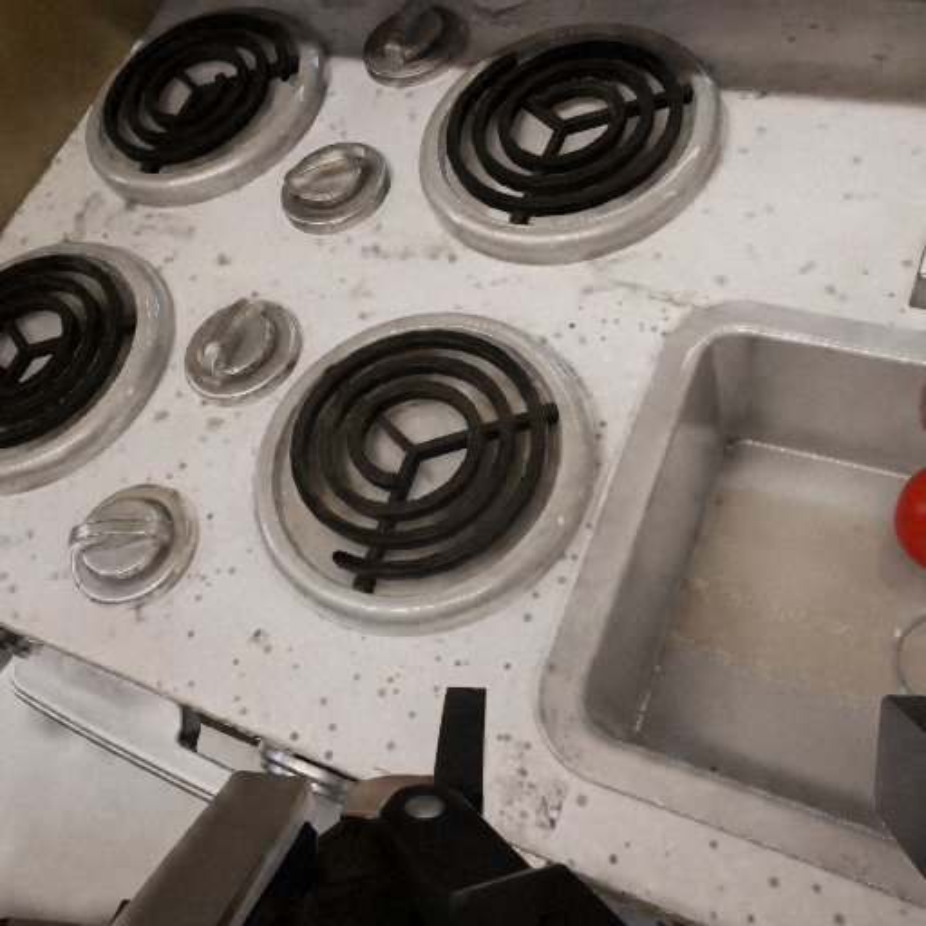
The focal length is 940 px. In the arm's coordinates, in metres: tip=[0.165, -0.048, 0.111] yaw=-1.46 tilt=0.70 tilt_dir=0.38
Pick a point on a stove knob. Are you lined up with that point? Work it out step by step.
Stove knob: at (415, 29)
Spot straight below the gripper: (697, 820)
Offset right in the image: about -0.103 m
Offset up in the image: about 0.368 m
Image right, in the arm's axes = (cos(yaw), sin(yaw)) = (cos(-1.46), sin(-1.46)) = (0.111, -0.994)
Image up, in the arm's axes = (-sin(yaw), cos(yaw)) = (0.994, 0.111)
Move = offset right * image right + offset up * image up = -0.103 * (0.111, -0.994) + 0.368 * (0.994, 0.111) = (0.354, 0.143) m
New position = tip + move = (0.165, -0.048) + (0.354, 0.143) = (0.519, 0.095) m
Distance to move = sqrt(0.354^2 + 0.143^2) = 0.382 m
Lined up (within 0.02 m)? 0.382 >= 0.02, so no
